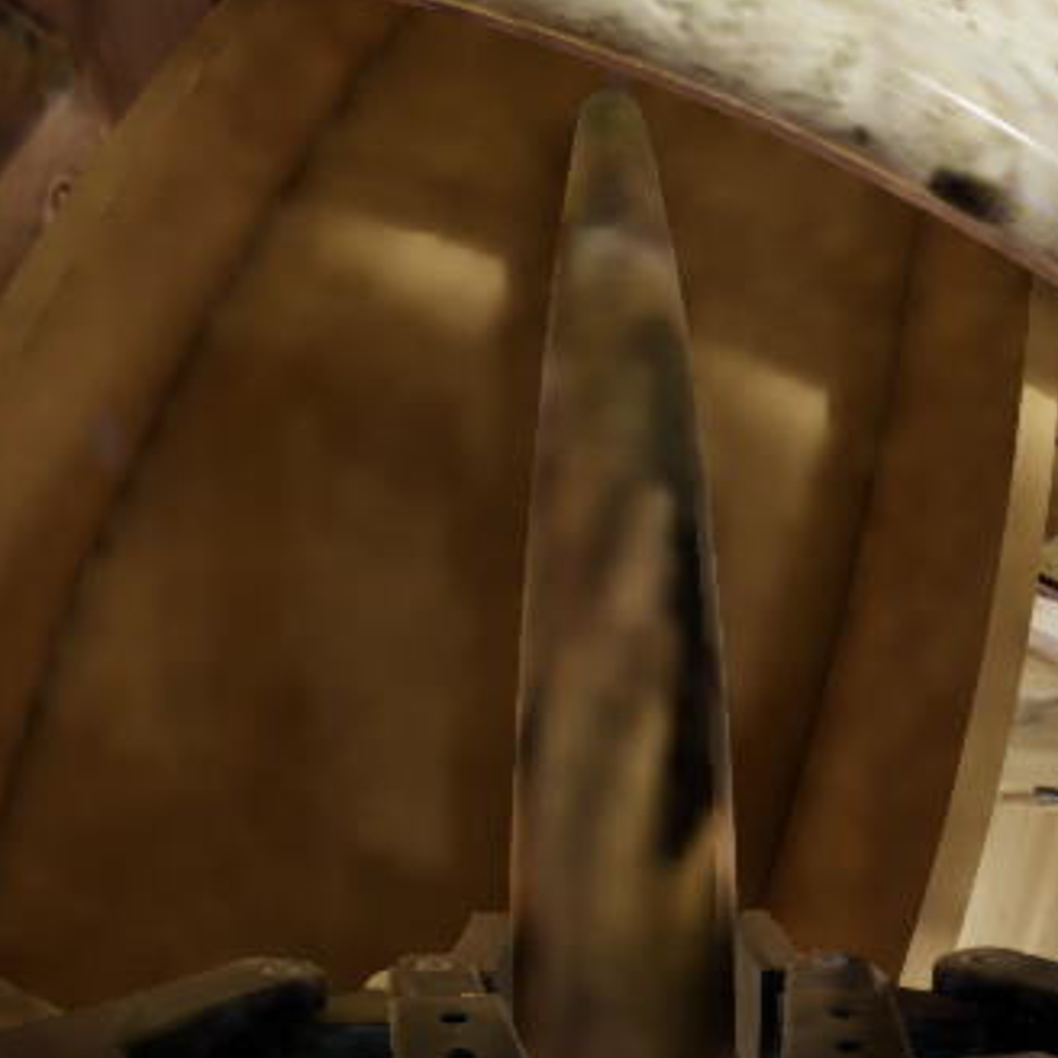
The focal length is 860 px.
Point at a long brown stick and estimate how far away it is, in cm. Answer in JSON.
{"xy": [578, 856], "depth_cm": 13.3}
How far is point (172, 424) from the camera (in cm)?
24.6
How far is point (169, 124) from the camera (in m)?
0.178
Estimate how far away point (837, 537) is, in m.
0.283
